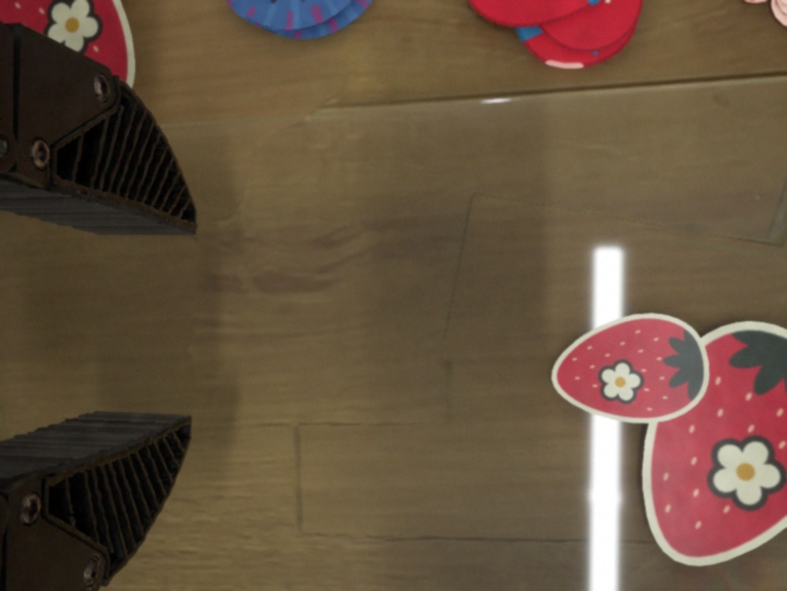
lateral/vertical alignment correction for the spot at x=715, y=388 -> Right by 144 mm; down by 18 mm.
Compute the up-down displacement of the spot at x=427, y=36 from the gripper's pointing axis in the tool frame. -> Up by 87 mm.
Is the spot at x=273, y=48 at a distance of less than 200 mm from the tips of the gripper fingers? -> Yes.
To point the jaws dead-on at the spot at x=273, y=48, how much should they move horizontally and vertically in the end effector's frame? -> Right by 14 mm; up by 86 mm.
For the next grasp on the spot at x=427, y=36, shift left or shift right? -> Right.
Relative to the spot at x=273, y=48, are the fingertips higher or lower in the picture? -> Lower.
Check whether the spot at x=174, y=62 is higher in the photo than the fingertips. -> Yes.
